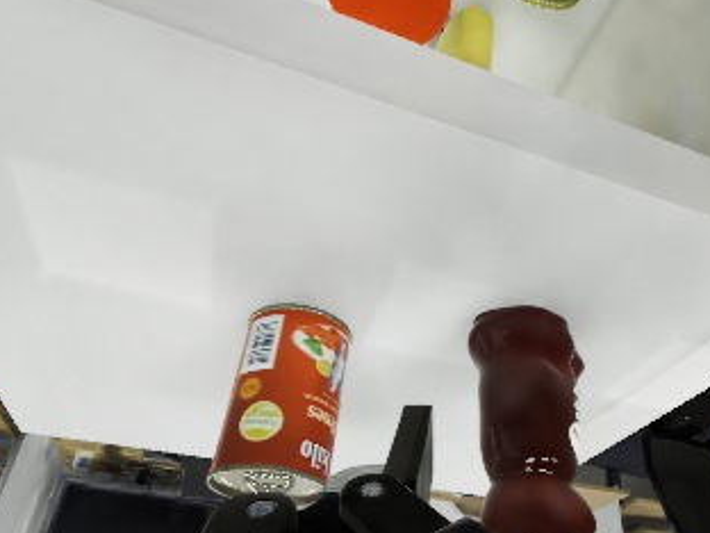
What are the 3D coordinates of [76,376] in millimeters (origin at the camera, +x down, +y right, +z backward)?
(71, -161, -409)

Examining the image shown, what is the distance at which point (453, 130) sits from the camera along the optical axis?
209mm

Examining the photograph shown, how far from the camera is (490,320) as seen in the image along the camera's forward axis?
0.917ft

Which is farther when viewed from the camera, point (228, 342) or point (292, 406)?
point (228, 342)

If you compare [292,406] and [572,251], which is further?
[292,406]

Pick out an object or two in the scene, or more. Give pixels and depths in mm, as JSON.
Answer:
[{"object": "red can", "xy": [256, 436], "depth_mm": 269}, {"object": "dark red bottle", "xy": [540, 376], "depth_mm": 252}]

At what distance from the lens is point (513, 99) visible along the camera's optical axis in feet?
0.743

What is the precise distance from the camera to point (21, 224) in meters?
0.290

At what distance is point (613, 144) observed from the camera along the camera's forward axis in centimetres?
22.7

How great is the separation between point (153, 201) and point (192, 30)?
3.23 inches

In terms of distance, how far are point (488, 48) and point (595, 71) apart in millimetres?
99

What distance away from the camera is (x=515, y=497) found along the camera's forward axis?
0.229 meters

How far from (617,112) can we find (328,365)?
1.068ft

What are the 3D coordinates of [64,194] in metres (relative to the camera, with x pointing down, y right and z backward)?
(-0.025, -0.106, -0.270)

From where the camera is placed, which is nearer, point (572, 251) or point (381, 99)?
point (381, 99)

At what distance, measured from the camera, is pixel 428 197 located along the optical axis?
236 millimetres

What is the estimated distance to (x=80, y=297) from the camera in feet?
1.087

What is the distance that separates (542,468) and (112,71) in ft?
0.690
